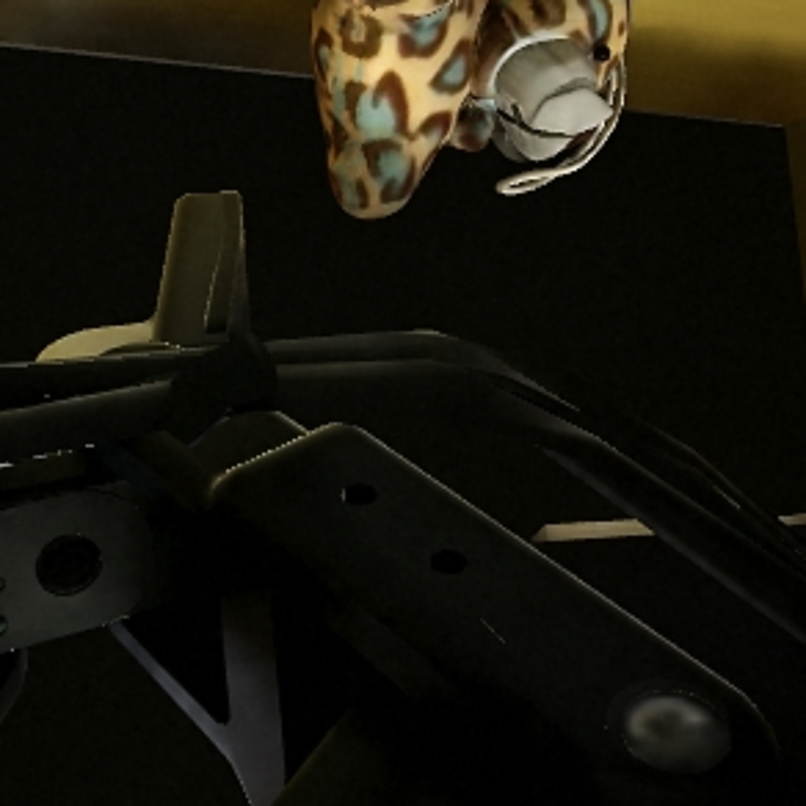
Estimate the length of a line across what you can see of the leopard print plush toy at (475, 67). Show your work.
True size ≈ 5.6 cm
Edges: (311, 67), (623, 67)
Size in pixels = 623 - 311 = 312 px
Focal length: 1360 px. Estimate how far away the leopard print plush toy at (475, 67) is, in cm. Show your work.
Distance = focal length · true size / size in pixels = 1360 · 5.6 / 312 = 24.4 cm
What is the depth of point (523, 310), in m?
0.33
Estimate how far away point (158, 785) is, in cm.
26.6
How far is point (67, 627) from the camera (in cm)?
11.6
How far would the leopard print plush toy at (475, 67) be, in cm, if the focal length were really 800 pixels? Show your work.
Distance = focal length · true size / size in pixels = 800 · 5.6 / 312 = 14.4 cm
